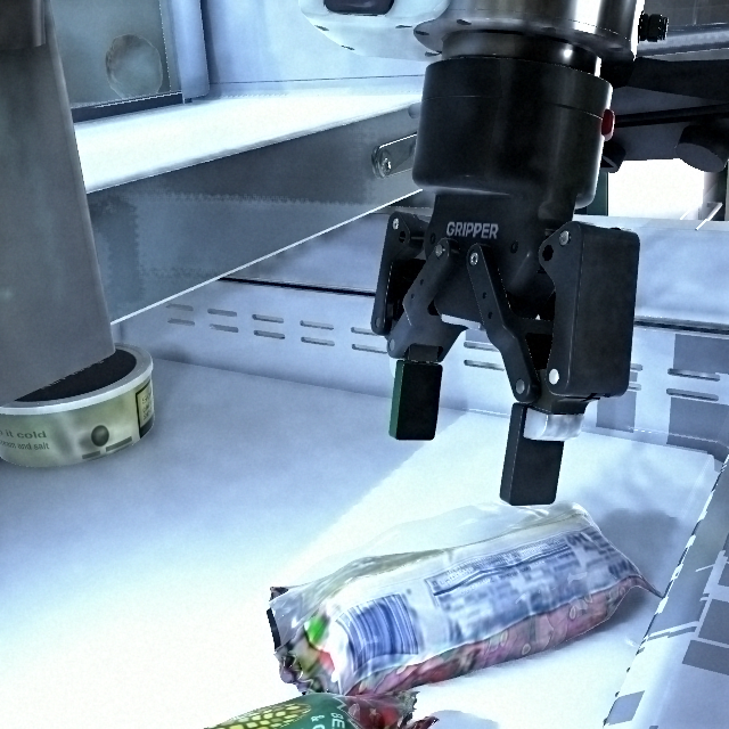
From the camera, how far is the crumpled food packet near (467, 567)? -> 37.9 cm.
From the camera, how far is the point at (390, 6)? -> 34.1 cm.
From the camera, how far is the point at (502, 620)? -> 37.3 cm.
